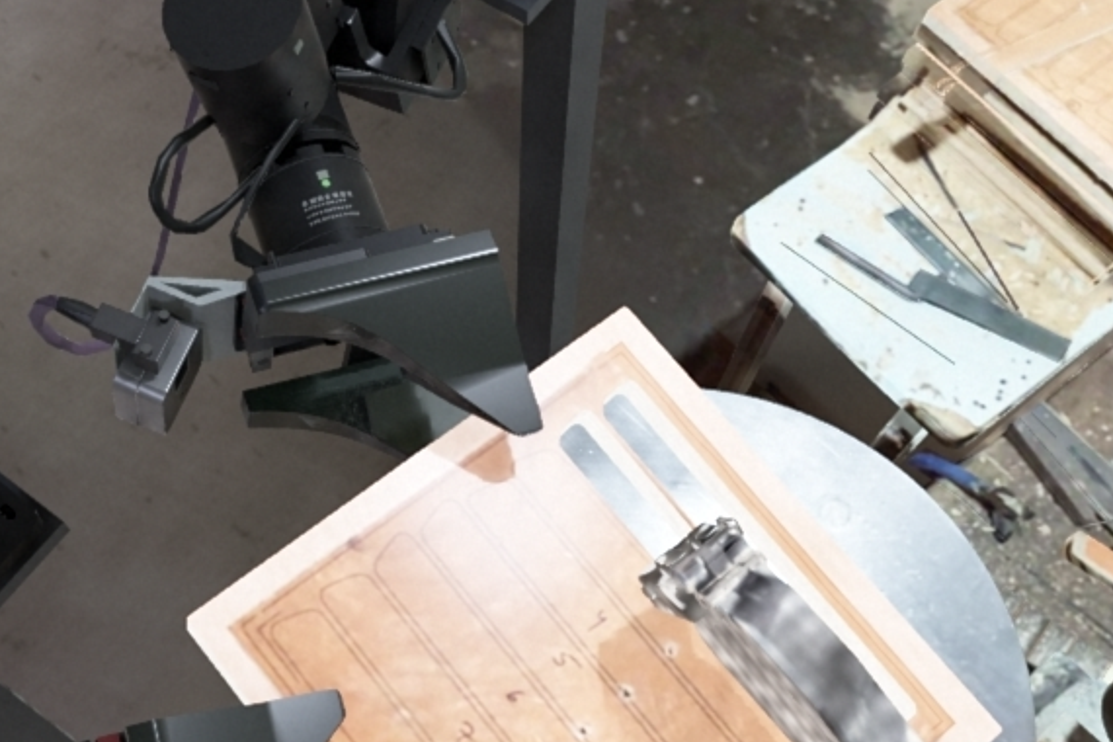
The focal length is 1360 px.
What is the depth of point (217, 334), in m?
0.59
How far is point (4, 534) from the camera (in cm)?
69.4
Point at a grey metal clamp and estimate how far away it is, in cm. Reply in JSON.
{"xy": [684, 604], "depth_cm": 49.1}
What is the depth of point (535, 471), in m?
0.57
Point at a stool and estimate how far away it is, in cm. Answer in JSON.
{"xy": [926, 399], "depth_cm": 110.5}
